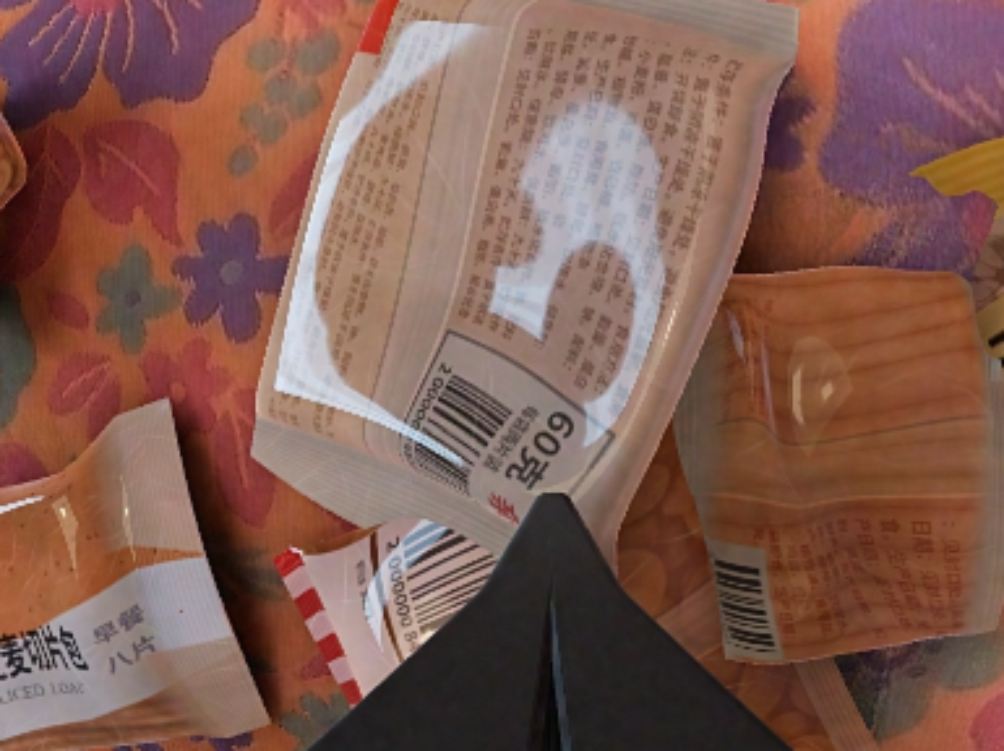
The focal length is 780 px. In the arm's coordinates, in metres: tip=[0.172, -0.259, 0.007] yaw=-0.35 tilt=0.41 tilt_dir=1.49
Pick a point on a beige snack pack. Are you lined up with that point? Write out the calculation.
Beige snack pack: pixel (462, 196)
Going straight down, the gripper lands at: (567, 482)
Gap right in the picture ~ -0.025 m
Gap up in the picture ~ 0.053 m
Picture right, in the arm's axes = (cos(yaw), sin(yaw)) = (cos(-0.35), sin(-0.35)) = (0.939, -0.343)
Picture up, in the arm's axes = (-sin(yaw), cos(yaw)) = (0.343, 0.939)
Move = gap right * picture right + gap up * picture up = -0.025 * (0.939, -0.343) + 0.053 * (0.343, 0.939) = (-0.005, 0.058) m
Target = tip + move = (0.172, -0.259) + (-0.005, 0.058) = (0.167, -0.201) m
Distance to move = sqrt((-0.005)**2 + 0.058**2) = 0.058 m
Lined up (within 0.02 m)? 0.058 >= 0.02, so no
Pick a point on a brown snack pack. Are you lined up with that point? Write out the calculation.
Brown snack pack: pixel (786, 449)
Going straight down, the gripper lands at: (567, 482)
Gap right in the picture ~ 0.044 m
Gap up in the picture ~ 0.001 m
Picture right, in the arm's axes = (cos(yaw), sin(yaw)) = (cos(-0.35), sin(-0.35)) = (0.939, -0.343)
Picture up, in the arm's axes = (-sin(yaw), cos(yaw)) = (0.343, 0.939)
Move = gap right * picture right + gap up * picture up = 0.044 * (0.939, -0.343) + 0.001 * (0.343, 0.939) = (0.042, -0.014) m
Target = tip + move = (0.172, -0.259) + (0.042, -0.014) = (0.214, -0.273) m
Distance to move = sqrt(0.042**2 + (-0.014)**2) = 0.044 m
Lined up (within 0.02 m)? 0.044 >= 0.02, so no
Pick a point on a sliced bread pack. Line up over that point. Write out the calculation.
Sliced bread pack: pixel (37, 590)
Going straight down, the gripper lands at: (567, 482)
Gap right in the picture ~ -0.155 m
Gap up in the picture ~ -0.050 m
Picture right, in the arm's axes = (cos(yaw), sin(yaw)) = (cos(-0.35), sin(-0.35)) = (0.939, -0.343)
Picture up, in the arm's axes = (-sin(yaw), cos(yaw)) = (0.343, 0.939)
Move = gap right * picture right + gap up * picture up = -0.155 * (0.939, -0.343) + (-0.050) * (0.343, 0.939) = (-0.163, 0.006) m
Target = tip + move = (0.172, -0.259) + (-0.163, 0.006) = (0.009, -0.253) m
Distance to move = sqrt((-0.163)**2 + 0.006**2) = 0.163 m
Lined up before the move (within 0.02 m)? 0.163 >= 0.02, so no
